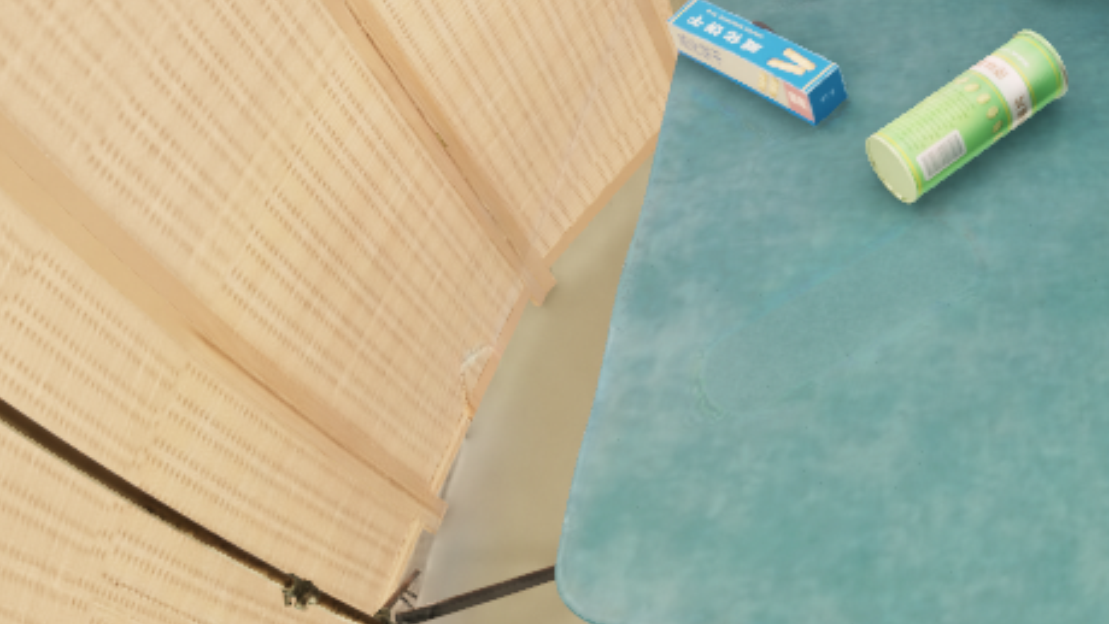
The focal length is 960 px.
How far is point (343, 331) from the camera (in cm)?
141.8
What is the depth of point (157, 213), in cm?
108.4
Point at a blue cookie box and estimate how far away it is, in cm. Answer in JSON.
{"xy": [729, 39], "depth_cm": 96.4}
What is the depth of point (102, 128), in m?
0.99
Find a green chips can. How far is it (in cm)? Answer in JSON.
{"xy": [934, 150], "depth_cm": 79.2}
